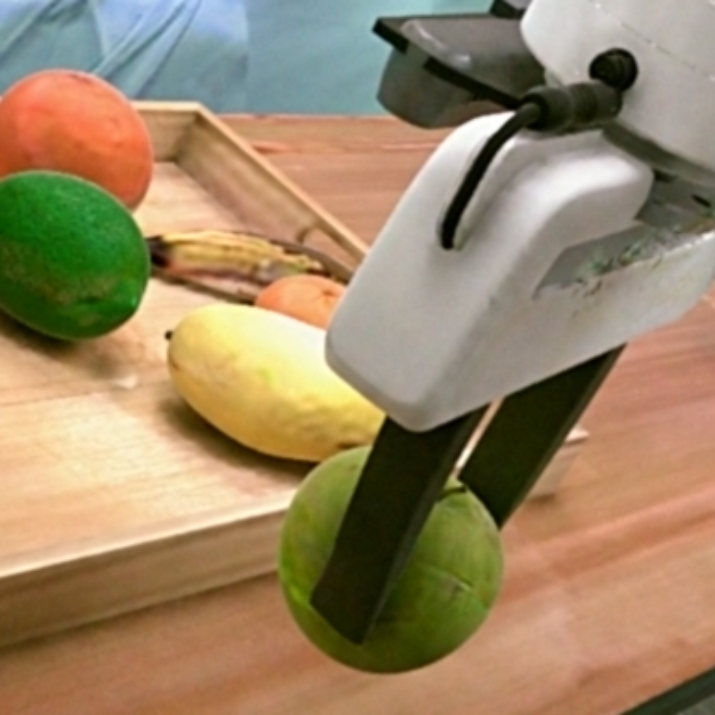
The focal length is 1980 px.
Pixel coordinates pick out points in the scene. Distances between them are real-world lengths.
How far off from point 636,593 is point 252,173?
30.0 cm

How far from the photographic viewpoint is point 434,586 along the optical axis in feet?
1.92

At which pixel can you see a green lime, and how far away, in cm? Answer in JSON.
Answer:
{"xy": [76, 258], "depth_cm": 80.4}

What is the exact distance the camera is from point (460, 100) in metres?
0.55

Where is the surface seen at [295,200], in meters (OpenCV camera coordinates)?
(-0.032, -0.080, 1.013)

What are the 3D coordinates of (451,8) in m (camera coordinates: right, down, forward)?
(0.080, -0.300, 1.692)

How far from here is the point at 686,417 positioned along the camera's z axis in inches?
43.50

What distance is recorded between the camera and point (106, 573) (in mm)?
680

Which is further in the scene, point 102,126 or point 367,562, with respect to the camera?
point 102,126

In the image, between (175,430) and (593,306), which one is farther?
(175,430)

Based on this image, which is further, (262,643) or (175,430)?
(175,430)

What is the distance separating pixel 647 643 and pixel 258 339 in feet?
0.72

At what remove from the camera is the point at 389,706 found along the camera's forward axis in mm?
737

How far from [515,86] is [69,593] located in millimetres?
243

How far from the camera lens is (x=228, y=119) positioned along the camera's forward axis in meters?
1.16

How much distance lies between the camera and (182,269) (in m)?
0.93

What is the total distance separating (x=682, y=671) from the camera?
862 millimetres

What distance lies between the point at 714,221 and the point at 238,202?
1.702 ft
